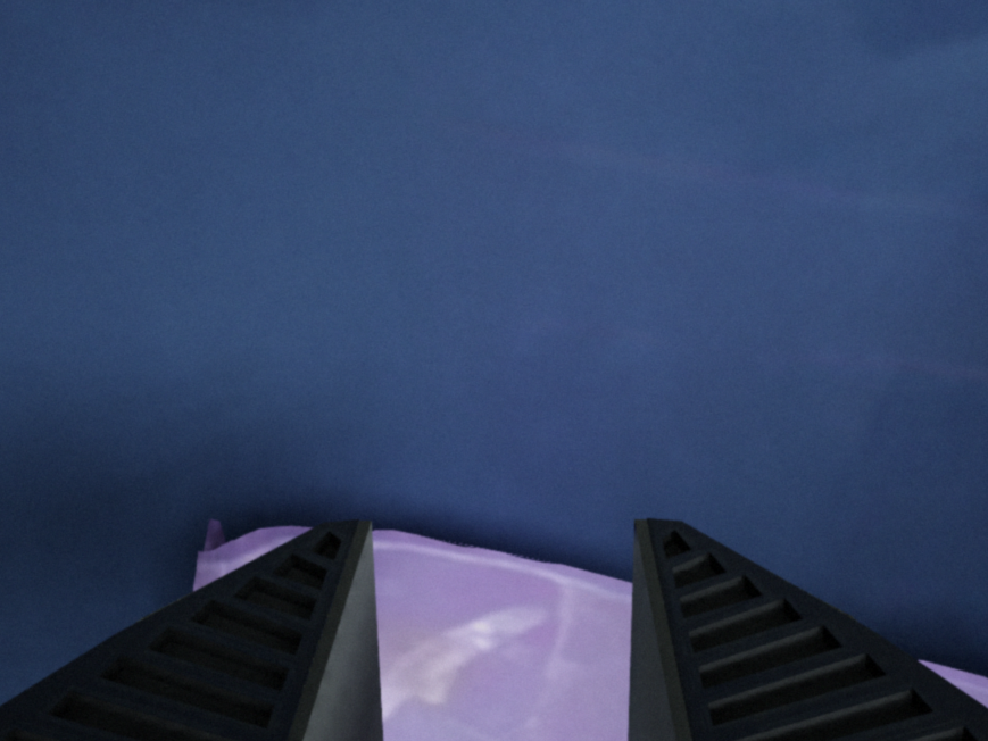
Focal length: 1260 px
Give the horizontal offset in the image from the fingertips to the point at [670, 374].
24 millimeters right
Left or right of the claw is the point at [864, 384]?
right
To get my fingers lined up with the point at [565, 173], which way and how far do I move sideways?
7 millimeters right
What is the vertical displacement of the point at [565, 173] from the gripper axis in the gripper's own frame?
31 millimeters up
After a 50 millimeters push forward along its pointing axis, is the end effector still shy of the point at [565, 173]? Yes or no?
yes
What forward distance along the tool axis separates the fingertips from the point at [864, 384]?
88 millimeters
